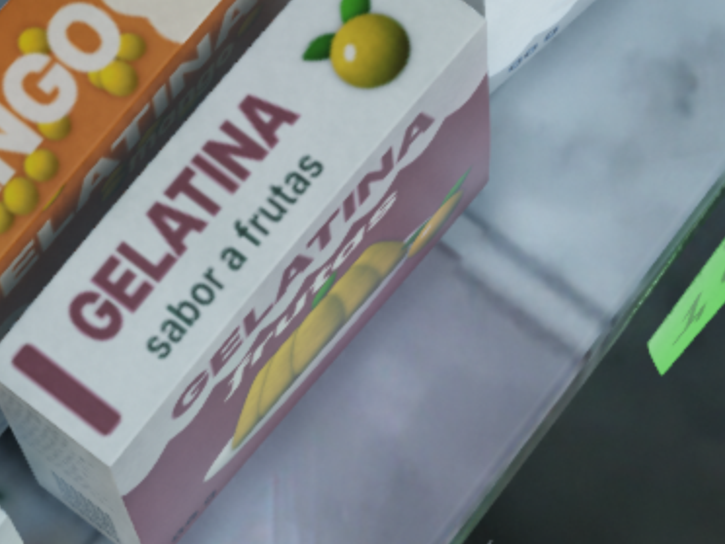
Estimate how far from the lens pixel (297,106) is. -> 22.7in
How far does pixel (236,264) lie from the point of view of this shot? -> 22.5in
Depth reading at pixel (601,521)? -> 32.6in
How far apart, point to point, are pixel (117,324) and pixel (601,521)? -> 10.8in
